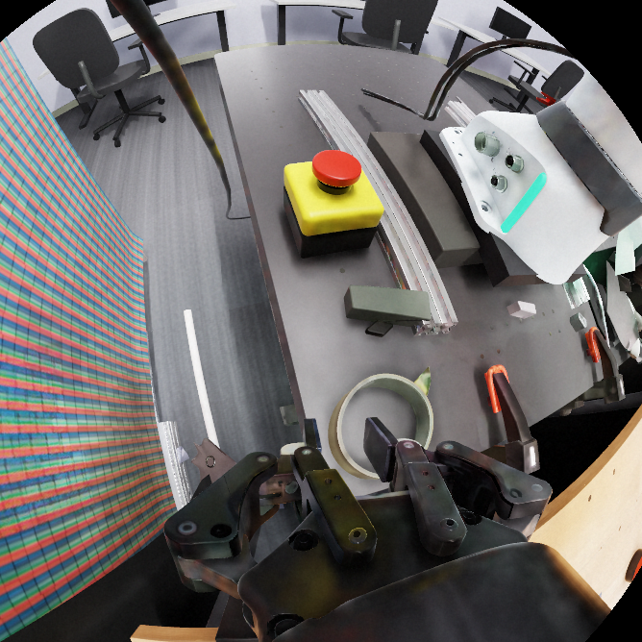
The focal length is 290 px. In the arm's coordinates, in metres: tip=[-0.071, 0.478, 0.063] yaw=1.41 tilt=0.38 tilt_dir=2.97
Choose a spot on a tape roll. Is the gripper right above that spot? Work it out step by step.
Tape roll: pixel (393, 383)
Spot straight below the gripper: (323, 429)
Gap right in the image ~ 0.057 m
Gap up in the image ~ 0.035 m
Image right, in the arm's axes = (cos(yaw), sin(yaw)) = (cos(1.41), sin(1.41)) = (0.160, 0.987)
Image up, in the arm's axes = (-sin(yaw), cos(yaw)) = (-0.987, 0.160)
Move = gap right * image right + gap up * image up = 0.057 * (0.160, 0.987) + 0.035 * (-0.987, 0.160) = (-0.025, 0.062) m
New position = tip + move = (-0.071, 0.478) + (-0.025, 0.062) = (-0.096, 0.540) m
Distance to move = sqrt((-0.025)**2 + 0.062**2) = 0.067 m
Lined up (within 0.02 m)? 0.067 >= 0.02, so no
